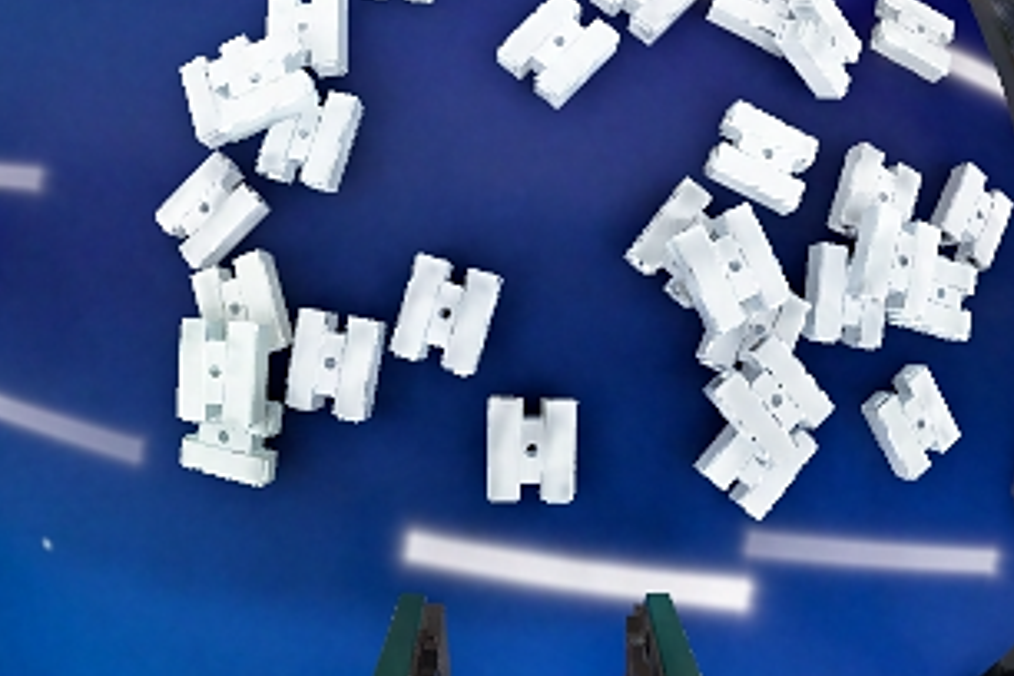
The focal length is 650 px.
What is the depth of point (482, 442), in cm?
13.4
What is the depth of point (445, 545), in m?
0.14
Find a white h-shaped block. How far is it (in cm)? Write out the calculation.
Location: (558, 425)
Edges: (487, 450), (575, 450)
Apparent size = 575 − 487 = 88 px
True size ≈ 1.7 cm
Depth = focal length × true size ÷ apparent size = 650 × 1.7 ÷ 88 = 12.6 cm
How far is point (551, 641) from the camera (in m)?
0.14
